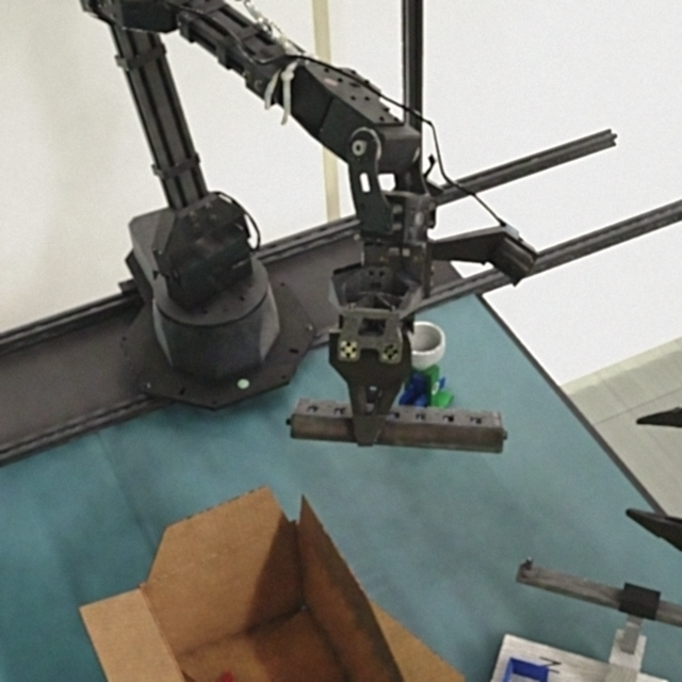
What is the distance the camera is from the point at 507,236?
2.779 ft

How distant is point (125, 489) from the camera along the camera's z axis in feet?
3.924

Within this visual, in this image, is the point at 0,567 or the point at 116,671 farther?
the point at 0,567

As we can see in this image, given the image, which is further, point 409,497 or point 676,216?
point 676,216

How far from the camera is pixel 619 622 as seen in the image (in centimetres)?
106.3

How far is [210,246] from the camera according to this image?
1.207 m

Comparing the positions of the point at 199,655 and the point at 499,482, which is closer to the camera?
the point at 199,655

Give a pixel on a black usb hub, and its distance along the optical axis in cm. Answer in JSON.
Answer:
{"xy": [478, 427], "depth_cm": 88.3}

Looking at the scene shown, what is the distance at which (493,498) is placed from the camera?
1.168 meters

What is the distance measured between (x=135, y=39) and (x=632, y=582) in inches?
26.88

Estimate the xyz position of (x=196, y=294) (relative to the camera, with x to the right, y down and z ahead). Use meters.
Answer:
(-0.150, -0.048, 1.216)

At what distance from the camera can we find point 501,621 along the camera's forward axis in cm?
106.9

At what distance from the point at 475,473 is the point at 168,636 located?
35.5 cm

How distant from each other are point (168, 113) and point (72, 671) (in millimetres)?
528

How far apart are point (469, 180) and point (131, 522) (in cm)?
64.4

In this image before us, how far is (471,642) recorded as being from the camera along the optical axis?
1.056 metres

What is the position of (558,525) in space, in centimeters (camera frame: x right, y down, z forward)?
(21.3, 18.0, 114.1)

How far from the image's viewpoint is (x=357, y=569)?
1.116 meters
